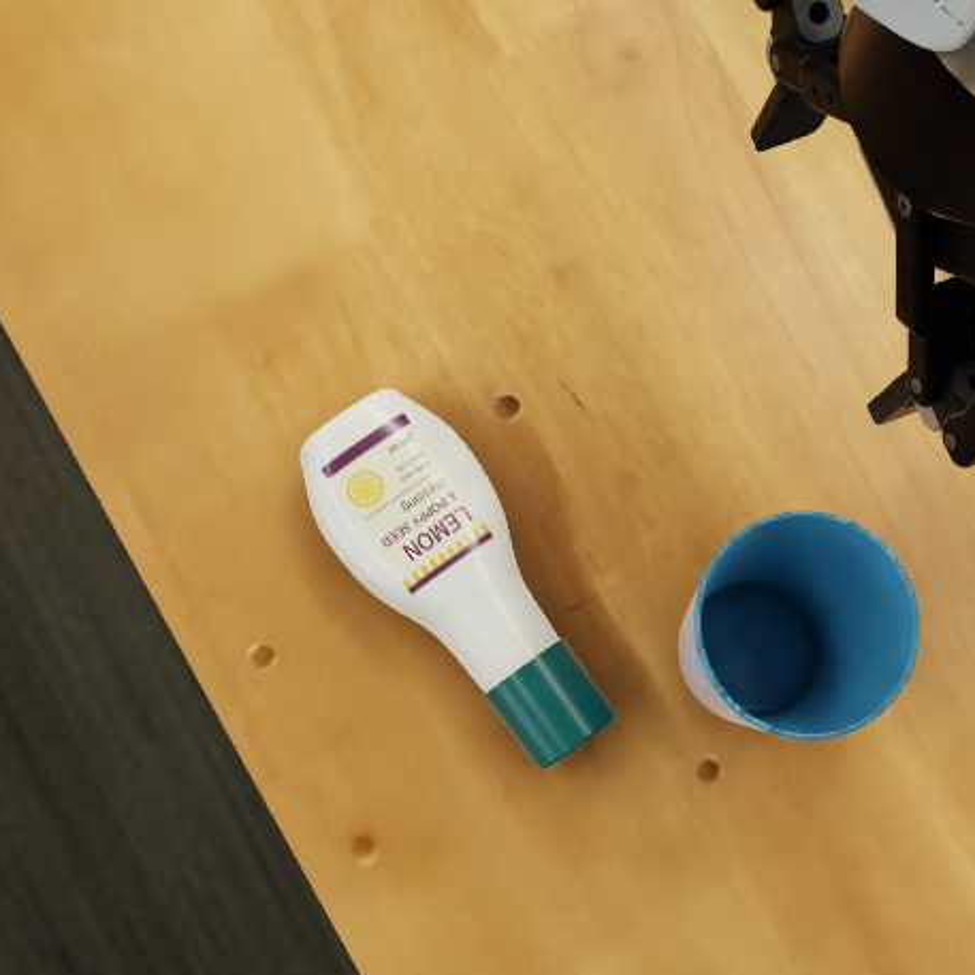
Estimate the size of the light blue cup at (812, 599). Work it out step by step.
Actual span ≈ 7.7 cm
Edges: (768, 733), (840, 516)
Apparent span = √((840 − 768)² + (733 − 516)²) = 229 px
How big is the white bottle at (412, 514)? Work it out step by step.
Actual span ≈ 11.0 cm
Edges: (339, 414), (522, 665)
Apparent span = √((522 − 339)² + (665 − 414)²) = 311 px
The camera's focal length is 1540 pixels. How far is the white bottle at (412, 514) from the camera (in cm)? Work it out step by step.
Distance from the camera = focal length × actual span ÷ apparent span = 1540 × 11.0 ÷ 311 = 54.5 cm
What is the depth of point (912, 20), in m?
0.29
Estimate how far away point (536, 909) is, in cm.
57.7
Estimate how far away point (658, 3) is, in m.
0.61
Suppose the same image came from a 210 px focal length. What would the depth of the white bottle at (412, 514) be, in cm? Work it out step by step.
Distance from the camera = focal length × actual span ÷ apparent span = 210 × 11.0 ÷ 311 = 7.4 cm
